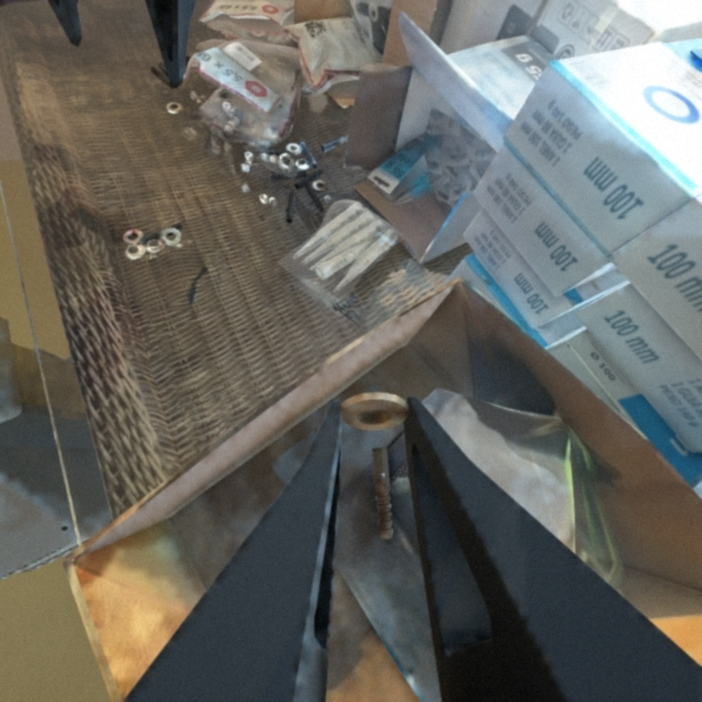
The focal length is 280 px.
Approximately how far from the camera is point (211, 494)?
17.9 cm

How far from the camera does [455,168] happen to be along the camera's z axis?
389mm

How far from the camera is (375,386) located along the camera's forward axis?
0.23 meters

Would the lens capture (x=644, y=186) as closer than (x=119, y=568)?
No

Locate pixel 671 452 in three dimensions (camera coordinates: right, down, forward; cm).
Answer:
(22.3, 7.1, 19.2)

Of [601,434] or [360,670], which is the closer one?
[360,670]

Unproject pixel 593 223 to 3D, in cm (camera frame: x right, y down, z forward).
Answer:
(16.2, -8.5, 18.5)

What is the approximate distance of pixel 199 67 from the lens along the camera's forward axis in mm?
385

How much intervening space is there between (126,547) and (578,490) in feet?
0.97

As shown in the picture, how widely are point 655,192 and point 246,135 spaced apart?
0.50m

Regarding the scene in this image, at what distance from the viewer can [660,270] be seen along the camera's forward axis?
0.534 feet

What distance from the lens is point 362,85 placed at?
1.119 feet

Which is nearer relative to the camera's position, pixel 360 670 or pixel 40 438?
pixel 360 670

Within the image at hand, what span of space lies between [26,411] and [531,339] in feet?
2.17

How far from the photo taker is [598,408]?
0.17 meters

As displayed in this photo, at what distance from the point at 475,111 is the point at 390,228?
152 mm

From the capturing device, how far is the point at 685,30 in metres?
0.32

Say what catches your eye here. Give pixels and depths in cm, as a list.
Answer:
- white parts bag (340, 37): 45.1 cm
